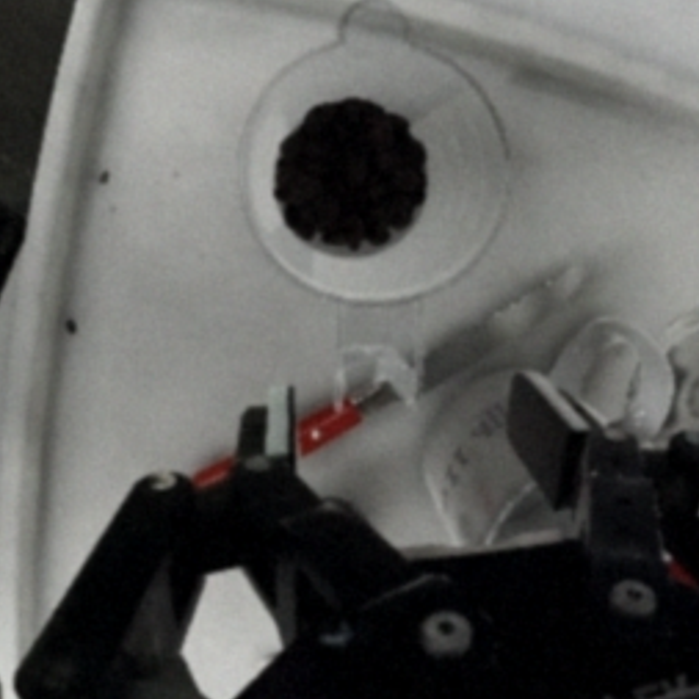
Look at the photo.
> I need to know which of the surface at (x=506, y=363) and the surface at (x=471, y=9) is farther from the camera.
I'd go with the surface at (x=506, y=363).
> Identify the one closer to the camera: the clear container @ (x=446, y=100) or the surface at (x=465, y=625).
The closer one is the surface at (x=465, y=625).
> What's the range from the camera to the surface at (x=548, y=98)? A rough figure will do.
It's 26 cm away.
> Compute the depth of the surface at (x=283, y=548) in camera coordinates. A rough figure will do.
The surface at (x=283, y=548) sits about 10 cm away.
